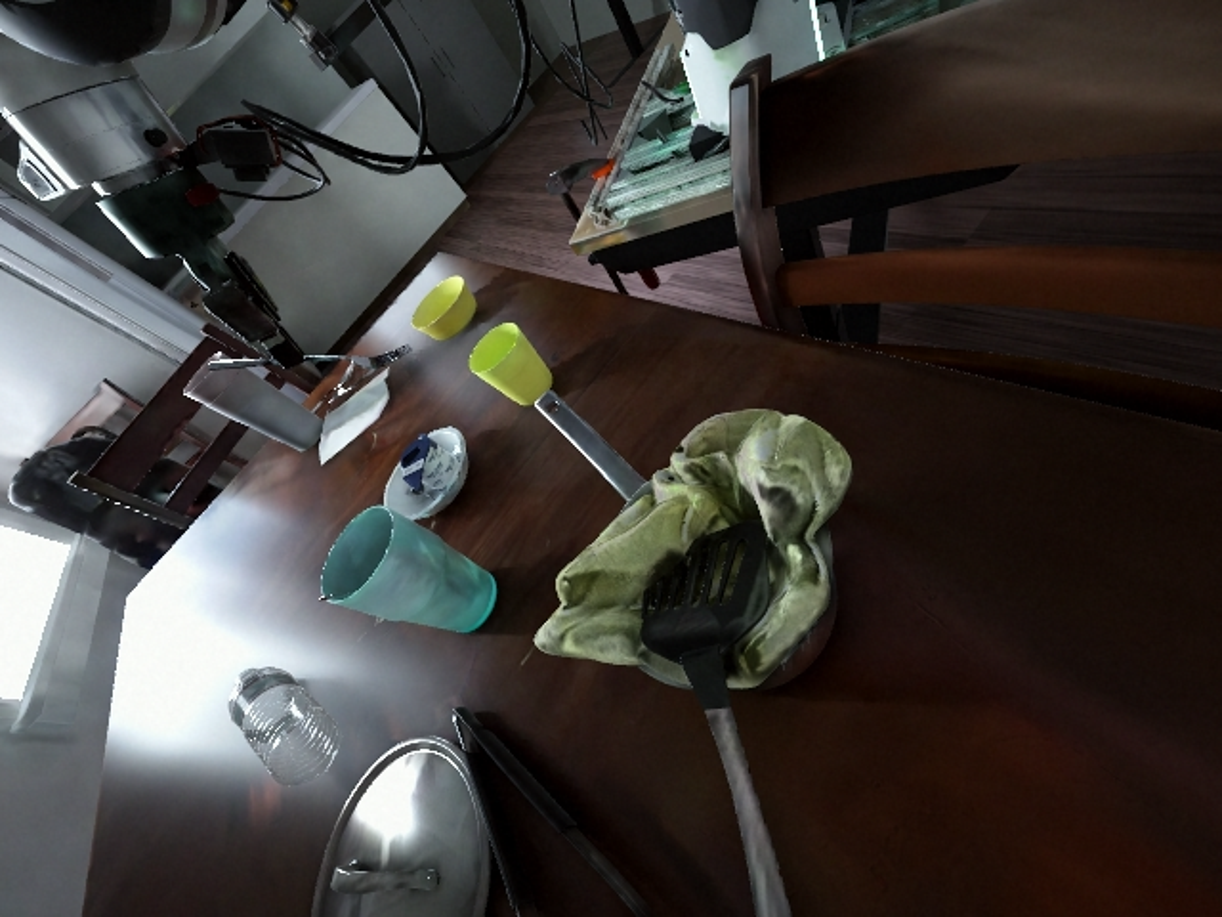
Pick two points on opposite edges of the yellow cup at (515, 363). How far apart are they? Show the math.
Physical span ≈ 6.6 cm
Edge pixels: (493, 385), (532, 347)
Span in pixels = √((532 - 493)² + (385 - 347)²) = 54 px
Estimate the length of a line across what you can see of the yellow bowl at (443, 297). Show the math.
Physical span ≈ 10.1 cm
Edge pixels: (425, 332), (467, 289)
Span in pixels = √((467 - 425)² + (332 - 289)²) = 60 px
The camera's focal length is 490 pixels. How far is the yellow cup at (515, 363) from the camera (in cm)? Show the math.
Distance from the camera = focal length × physical span / span in pixels = 490 × 6.6 / 54 = 59.9 cm
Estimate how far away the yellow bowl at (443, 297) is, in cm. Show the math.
Distance from the camera = focal length × physical span / span in pixels = 490 × 10.1 / 60 = 82.5 cm
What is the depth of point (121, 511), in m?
1.608
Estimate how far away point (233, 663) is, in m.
0.692
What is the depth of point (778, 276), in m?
0.464
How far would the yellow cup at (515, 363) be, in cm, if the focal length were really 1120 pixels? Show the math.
Distance from the camera = focal length × physical span / span in pixels = 1120 × 6.6 / 54 = 136.9 cm
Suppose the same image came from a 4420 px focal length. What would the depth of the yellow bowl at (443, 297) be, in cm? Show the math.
Distance from the camera = focal length × physical span / span in pixels = 4420 × 10.1 / 60 = 744.0 cm
